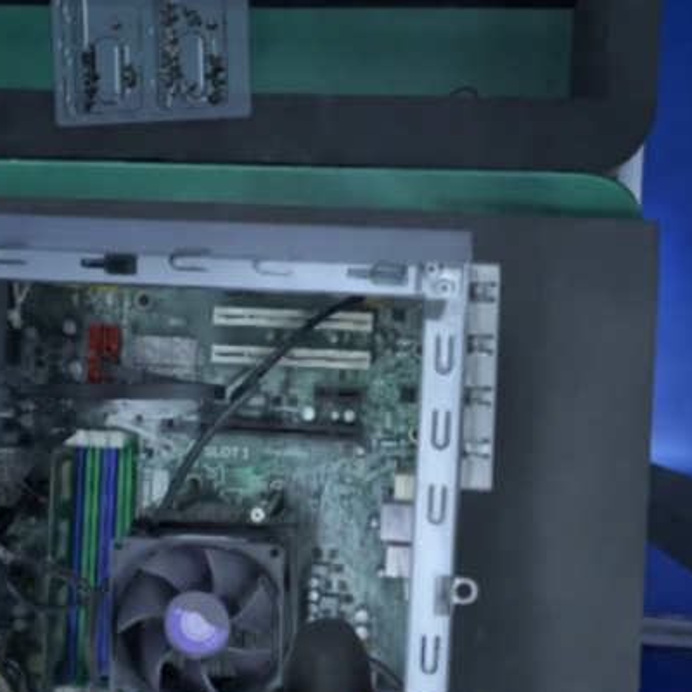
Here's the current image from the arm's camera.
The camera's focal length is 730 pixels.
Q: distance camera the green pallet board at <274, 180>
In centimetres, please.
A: Close to 43.1 centimetres.
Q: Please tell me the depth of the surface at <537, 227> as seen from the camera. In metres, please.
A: I'd estimate 0.411 metres.
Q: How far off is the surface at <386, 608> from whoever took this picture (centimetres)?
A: Roughly 39.0 centimetres.
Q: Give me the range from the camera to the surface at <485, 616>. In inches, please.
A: Roughly 15.7 inches from the viewpoint.
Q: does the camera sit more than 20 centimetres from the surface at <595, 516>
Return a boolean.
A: true
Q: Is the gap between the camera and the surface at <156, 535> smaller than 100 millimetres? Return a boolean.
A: false
